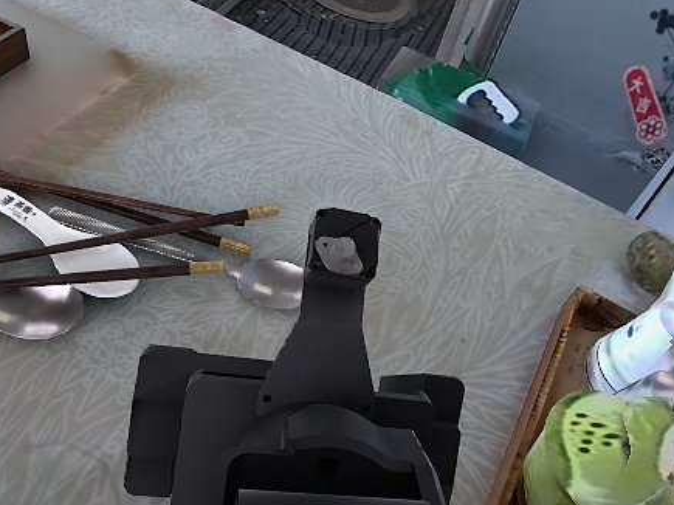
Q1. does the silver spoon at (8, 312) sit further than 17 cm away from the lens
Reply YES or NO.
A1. YES

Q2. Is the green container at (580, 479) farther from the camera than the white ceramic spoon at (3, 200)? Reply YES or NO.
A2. NO

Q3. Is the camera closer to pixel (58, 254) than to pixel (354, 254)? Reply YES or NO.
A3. NO

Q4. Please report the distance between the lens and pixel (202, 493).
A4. 25.8 cm, roughly.

